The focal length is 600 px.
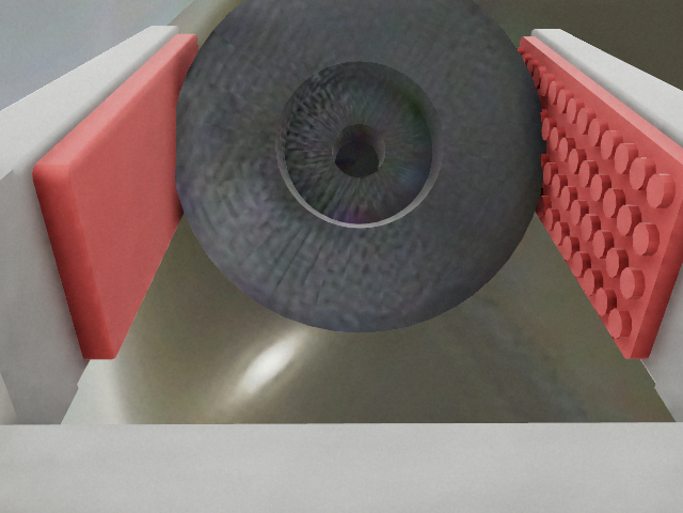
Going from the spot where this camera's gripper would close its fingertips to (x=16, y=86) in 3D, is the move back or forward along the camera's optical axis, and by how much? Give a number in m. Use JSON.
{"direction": "forward", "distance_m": 0.031}

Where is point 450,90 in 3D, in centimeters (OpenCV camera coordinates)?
(1.6, -2.4, 8.7)

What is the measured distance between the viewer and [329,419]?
154mm

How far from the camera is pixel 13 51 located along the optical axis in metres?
0.132

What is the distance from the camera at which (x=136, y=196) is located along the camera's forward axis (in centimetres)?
6.9

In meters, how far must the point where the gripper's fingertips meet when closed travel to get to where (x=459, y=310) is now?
0.071

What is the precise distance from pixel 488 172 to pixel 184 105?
0.044m

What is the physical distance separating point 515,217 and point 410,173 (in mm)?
17

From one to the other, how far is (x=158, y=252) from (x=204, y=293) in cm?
8.0

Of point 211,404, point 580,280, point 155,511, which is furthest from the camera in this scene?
point 211,404

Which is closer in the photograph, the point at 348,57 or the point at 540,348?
the point at 348,57

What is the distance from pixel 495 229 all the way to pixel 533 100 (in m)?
0.019

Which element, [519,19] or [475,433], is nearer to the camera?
[475,433]

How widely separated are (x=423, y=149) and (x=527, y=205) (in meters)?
0.017

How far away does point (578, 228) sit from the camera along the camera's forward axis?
7.5 centimetres

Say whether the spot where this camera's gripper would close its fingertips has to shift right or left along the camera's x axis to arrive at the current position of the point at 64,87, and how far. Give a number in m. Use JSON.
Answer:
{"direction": "left", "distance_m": 0.034}

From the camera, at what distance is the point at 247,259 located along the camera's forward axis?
0.085m

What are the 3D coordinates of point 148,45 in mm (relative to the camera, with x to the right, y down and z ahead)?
(-27, -30, 86)

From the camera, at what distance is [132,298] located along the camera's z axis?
0.068 m

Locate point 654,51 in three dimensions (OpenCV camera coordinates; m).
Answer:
(0.084, -0.055, 0.161)

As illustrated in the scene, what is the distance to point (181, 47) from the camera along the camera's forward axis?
0.090 metres

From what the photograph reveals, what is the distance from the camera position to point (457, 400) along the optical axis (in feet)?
0.507

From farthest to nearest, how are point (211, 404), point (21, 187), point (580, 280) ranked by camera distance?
point (211, 404) > point (580, 280) > point (21, 187)

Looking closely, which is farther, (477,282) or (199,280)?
(199,280)

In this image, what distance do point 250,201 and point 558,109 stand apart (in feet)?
0.143

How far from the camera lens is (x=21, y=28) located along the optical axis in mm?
131

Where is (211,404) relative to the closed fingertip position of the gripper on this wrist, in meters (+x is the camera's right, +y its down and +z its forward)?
(-0.035, 0.065, 0.048)
